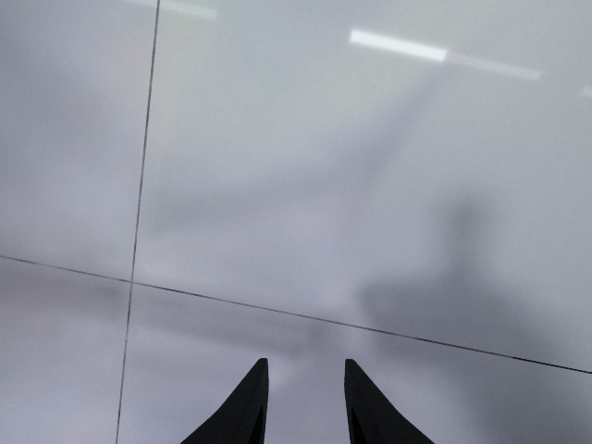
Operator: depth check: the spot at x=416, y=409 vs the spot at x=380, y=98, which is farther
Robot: The spot at x=416, y=409.
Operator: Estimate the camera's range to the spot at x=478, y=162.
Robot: ~19.5 cm.
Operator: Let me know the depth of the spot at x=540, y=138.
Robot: ~19.1 cm.
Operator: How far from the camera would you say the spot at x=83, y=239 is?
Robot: ~21.2 cm.
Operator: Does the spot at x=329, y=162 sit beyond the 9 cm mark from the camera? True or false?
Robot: True.
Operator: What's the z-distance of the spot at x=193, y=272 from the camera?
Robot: ~21.5 cm.
